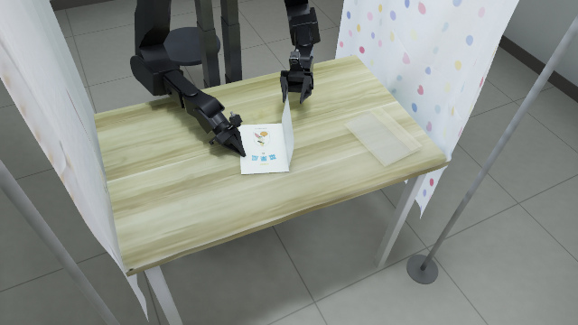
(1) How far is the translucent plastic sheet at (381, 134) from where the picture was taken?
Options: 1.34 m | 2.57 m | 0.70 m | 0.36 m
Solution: 1.34 m
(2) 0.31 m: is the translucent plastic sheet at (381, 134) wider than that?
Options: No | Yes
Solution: No
